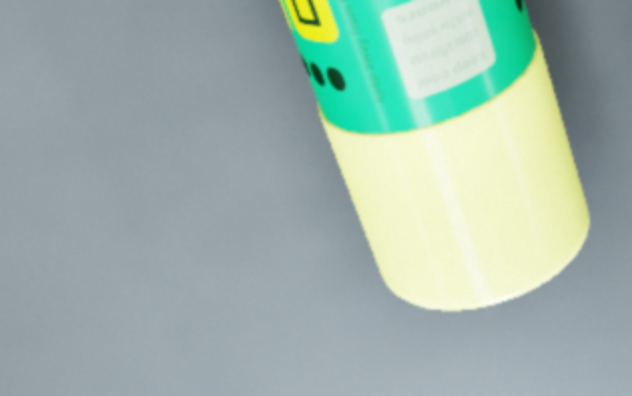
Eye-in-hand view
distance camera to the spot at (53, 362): 258 mm
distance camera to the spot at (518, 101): 208 mm
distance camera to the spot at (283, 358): 260 mm
